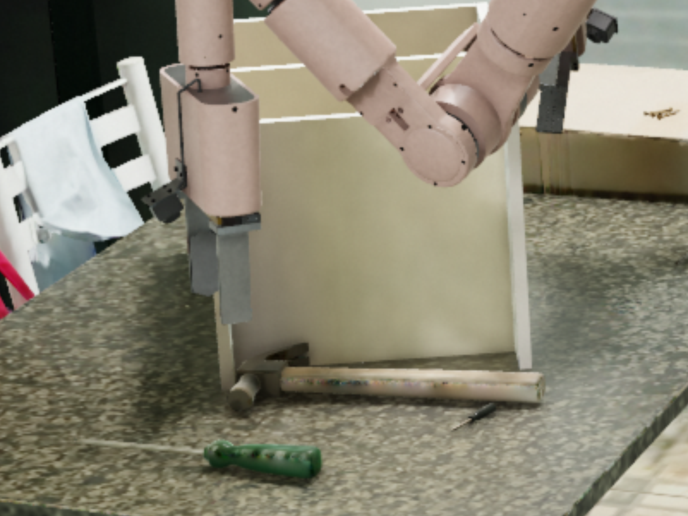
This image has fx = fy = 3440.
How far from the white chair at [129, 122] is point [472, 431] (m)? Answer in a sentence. Measured in 3D, the distance from point [472, 431] to the white chair at [129, 122] is 1.08 metres.
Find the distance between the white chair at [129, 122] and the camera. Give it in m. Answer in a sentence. From the viewpoint of this photo, the white chair at [129, 122] is 4.14 metres away.
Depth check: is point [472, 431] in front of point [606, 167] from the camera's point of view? Yes
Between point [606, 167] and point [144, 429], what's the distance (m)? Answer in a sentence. Measured point to point, point [606, 167] and point [144, 429] are 0.78 metres apart.
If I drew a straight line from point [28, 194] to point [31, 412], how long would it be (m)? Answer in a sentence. A straight line from point [28, 194] to point [31, 412] would be 0.68 metres long.
